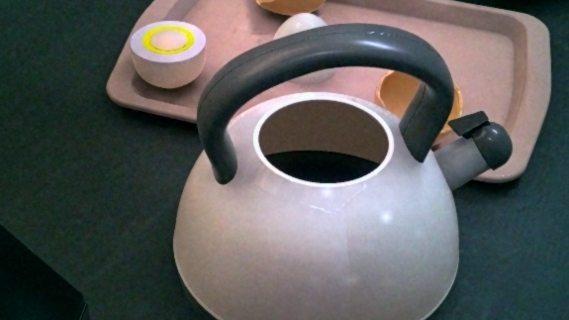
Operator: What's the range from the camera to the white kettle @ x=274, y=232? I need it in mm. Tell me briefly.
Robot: The white kettle @ x=274, y=232 sits about 429 mm away.
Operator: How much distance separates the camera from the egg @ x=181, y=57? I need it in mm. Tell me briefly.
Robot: Somewhere near 562 mm.
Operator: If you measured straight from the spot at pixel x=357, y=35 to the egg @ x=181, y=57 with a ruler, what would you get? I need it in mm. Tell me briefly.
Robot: They're about 165 mm apart.
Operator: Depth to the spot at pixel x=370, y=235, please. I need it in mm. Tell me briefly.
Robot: Maybe 429 mm.
